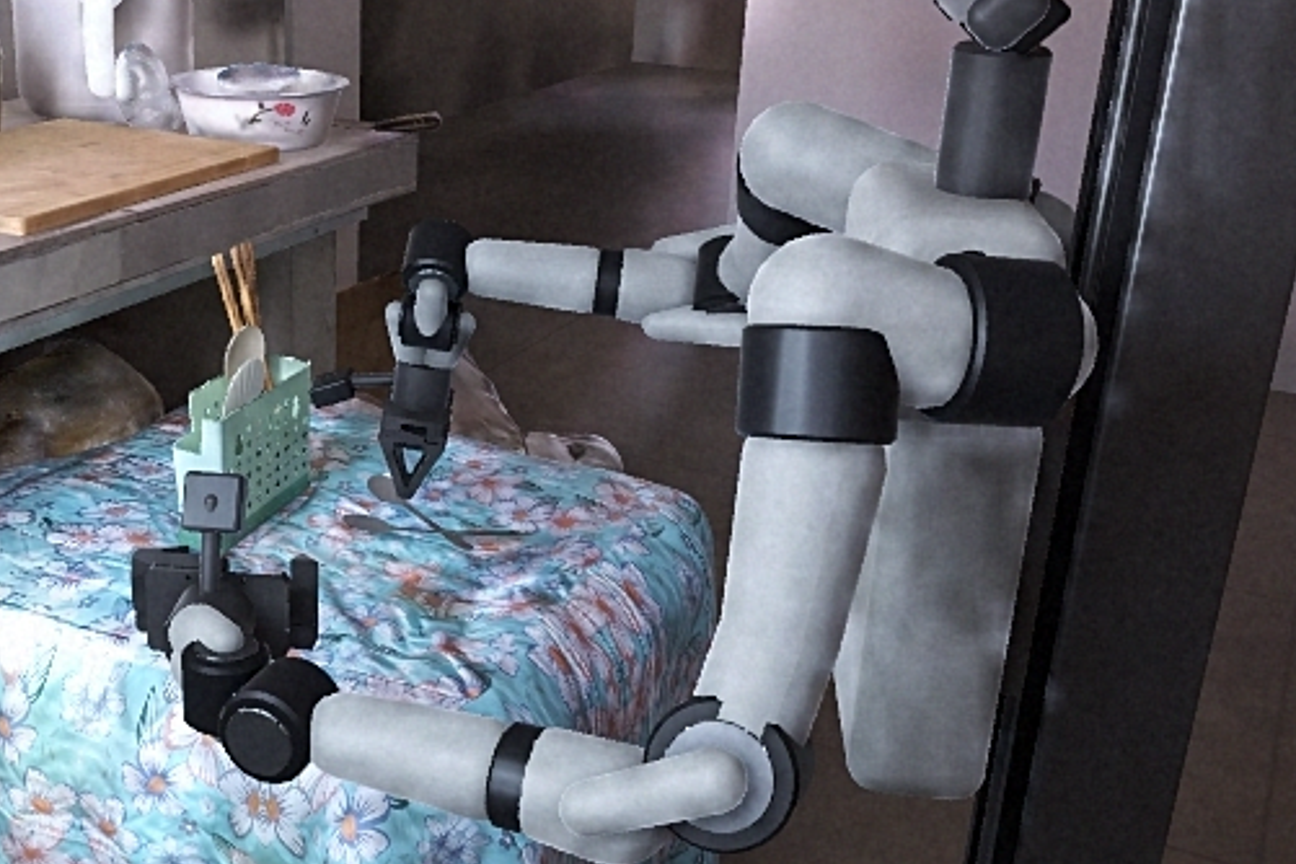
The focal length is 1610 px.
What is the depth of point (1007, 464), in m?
1.011
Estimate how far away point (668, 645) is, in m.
1.631
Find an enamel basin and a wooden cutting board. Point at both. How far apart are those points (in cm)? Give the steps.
Enamel basin: at (298, 104), depth: about 197.7 cm
Wooden cutting board: at (91, 182), depth: about 171.2 cm
Offset across the image: about 23.9 cm
Depth offset = 197.7 - 171.2 = 26.5 cm
Distance = sqrt(offset across the image^2 + depth offset^2) = sqrt(23.9^2 + 26.5^2) = 35.7 cm
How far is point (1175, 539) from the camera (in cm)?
104.9
